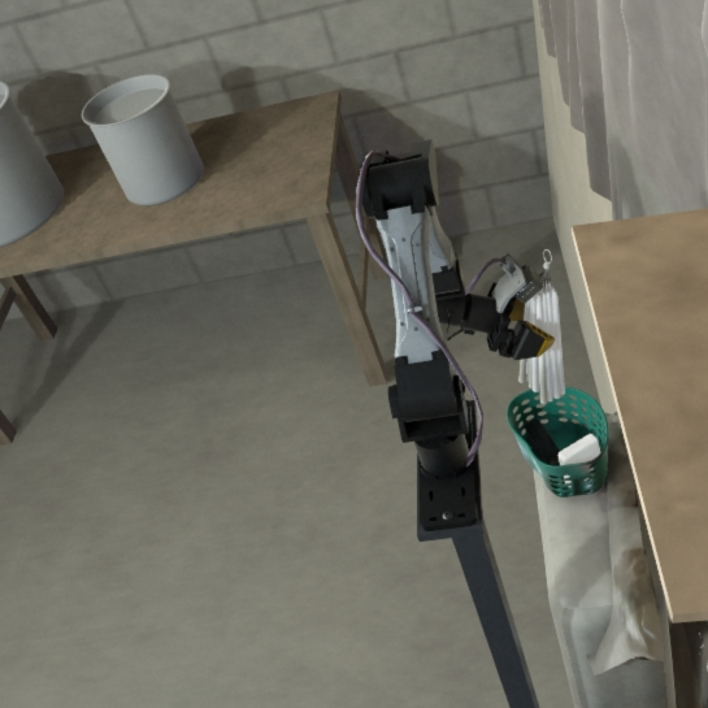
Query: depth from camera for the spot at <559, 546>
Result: Around 5.3 feet
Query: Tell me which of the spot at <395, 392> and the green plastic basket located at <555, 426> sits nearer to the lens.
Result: The spot at <395, 392>
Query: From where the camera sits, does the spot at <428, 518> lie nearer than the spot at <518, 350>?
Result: Yes
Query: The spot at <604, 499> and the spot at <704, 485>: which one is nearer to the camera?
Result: The spot at <704, 485>
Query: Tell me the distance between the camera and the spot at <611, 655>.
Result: Around 5.0 feet
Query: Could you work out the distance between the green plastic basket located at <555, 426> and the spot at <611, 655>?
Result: Around 1.4 feet
